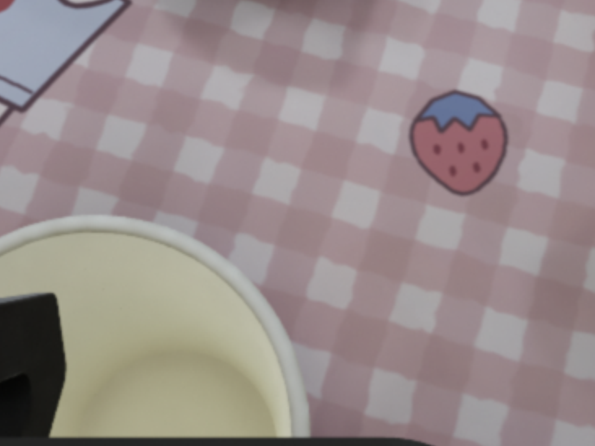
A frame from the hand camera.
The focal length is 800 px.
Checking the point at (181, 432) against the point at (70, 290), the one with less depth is the point at (70, 290).
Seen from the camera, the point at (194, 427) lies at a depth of 0.209 m.
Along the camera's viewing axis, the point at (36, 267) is 0.146 m out.
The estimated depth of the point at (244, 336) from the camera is 0.163 m.
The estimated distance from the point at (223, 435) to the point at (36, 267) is 0.083 m.
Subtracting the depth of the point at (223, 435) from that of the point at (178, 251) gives -0.072 m.
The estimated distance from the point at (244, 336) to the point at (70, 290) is 0.036 m.
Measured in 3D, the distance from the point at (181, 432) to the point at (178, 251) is 0.089 m.
